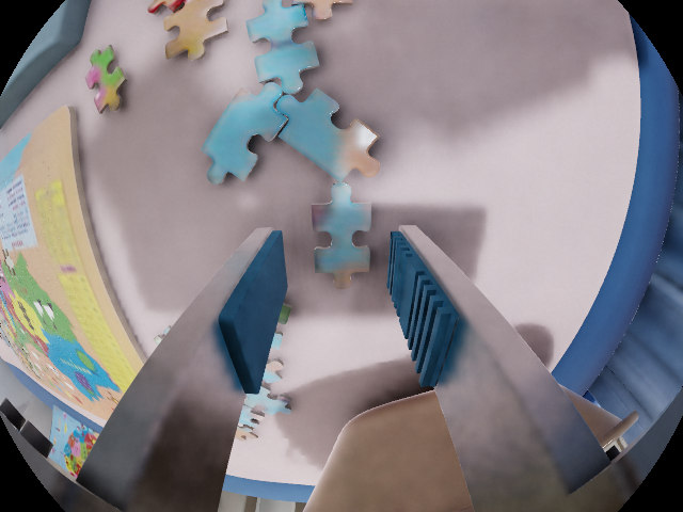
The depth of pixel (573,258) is 10cm.
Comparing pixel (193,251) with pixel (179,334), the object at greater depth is pixel (193,251).
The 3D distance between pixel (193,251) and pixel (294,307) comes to 5cm.
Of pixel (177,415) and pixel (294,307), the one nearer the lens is pixel (177,415).
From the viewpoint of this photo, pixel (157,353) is 3cm away.
